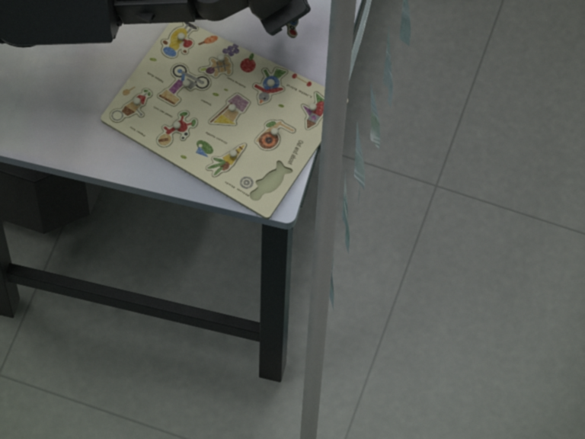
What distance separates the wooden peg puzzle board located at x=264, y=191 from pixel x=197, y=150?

About 0.12 m apart.

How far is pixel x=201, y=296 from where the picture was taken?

Somewhere near 3.95 m.

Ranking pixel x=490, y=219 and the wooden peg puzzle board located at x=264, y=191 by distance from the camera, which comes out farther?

Pixel x=490, y=219, it's more distant.

